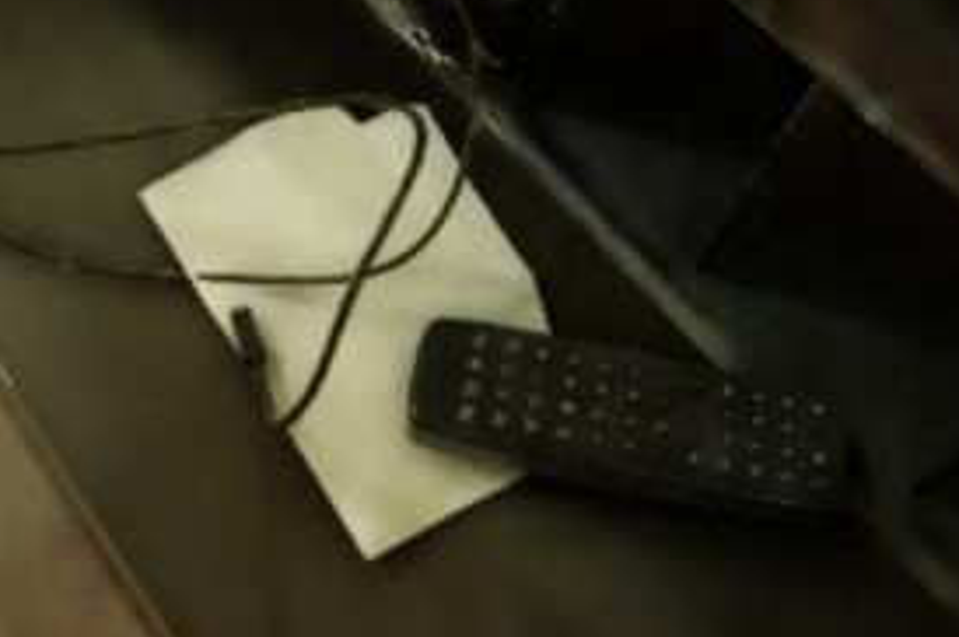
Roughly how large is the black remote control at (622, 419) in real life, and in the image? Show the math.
Actual size: about 16.1 cm
Edges: (410, 378), (846, 464)
Size in the image = sqrt((846 - 410)^2 + (464 - 378)^2) = 444 px
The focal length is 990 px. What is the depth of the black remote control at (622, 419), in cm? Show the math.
Depth = focal length * actual size / size in the image = 990 * 16.1 / 444 = 35.9 cm
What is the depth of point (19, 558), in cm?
32.2
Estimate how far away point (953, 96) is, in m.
0.312
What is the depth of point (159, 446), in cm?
34.8
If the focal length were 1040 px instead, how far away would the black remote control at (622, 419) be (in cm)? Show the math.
Depth = focal length * actual size / size in the image = 1040 * 16.1 / 444 = 37.7 cm
